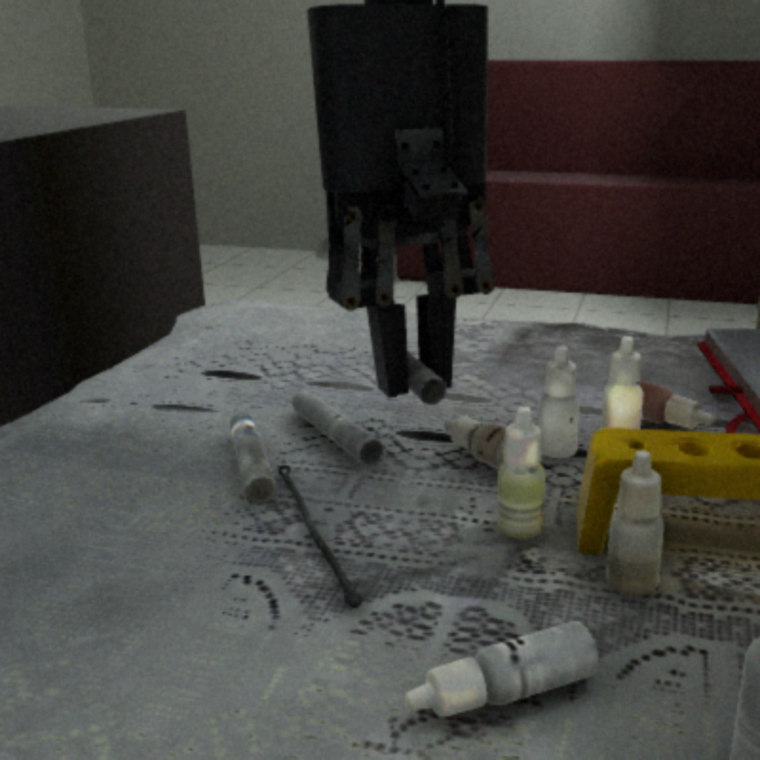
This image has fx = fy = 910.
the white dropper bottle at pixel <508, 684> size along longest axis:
4.6 cm.
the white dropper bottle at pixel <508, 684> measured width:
2.1 cm.
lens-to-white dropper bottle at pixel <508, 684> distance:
33.7 cm.
